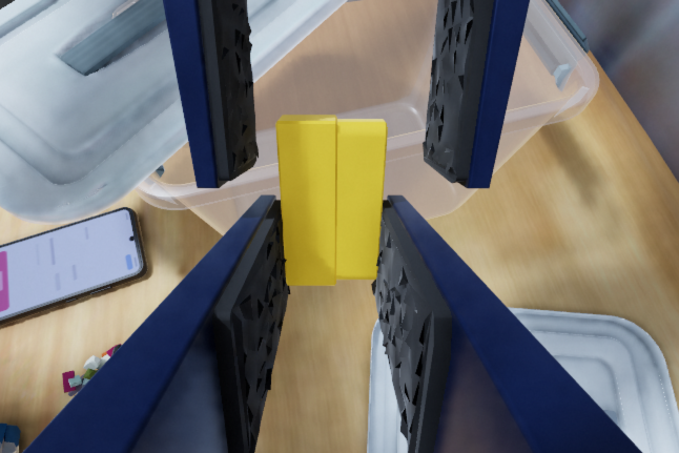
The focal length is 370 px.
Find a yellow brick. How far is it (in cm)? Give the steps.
Position in the image: (324, 238)
Edge pixels: (331, 114), (331, 285)
Apparent size = 285 - 114 = 171 px
Actual size ≈ 3.7 cm
Distance from the camera = focal length · actual size / apparent size = 370 · 3.7 / 171 = 8.0 cm
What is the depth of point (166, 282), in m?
0.356
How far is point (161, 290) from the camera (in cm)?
35.3
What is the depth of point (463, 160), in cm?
6.3
